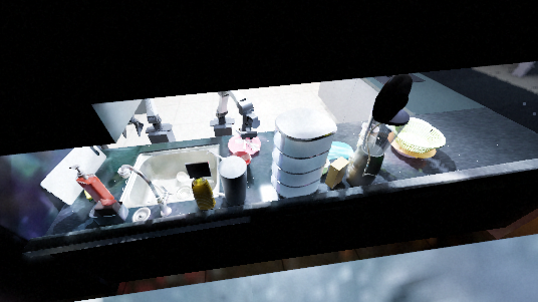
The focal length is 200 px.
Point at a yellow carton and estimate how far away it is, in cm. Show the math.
Location: (330, 182)
Edges: (330, 186), (342, 157)
Apparent size = sqrt((342 - 330)^2 + (186 - 157)^2) = 31 px
Real size: about 17.4 cm
Depth = focal length * real size / apparent size = 200 * 17.4 / 31 = 112.3 cm
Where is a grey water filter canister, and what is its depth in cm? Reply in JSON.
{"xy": [239, 186], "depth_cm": 90.9}
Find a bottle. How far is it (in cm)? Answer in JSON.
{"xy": [200, 185], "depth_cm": 87.7}
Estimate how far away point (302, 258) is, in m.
1.550
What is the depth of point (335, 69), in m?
0.504
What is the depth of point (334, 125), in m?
0.817
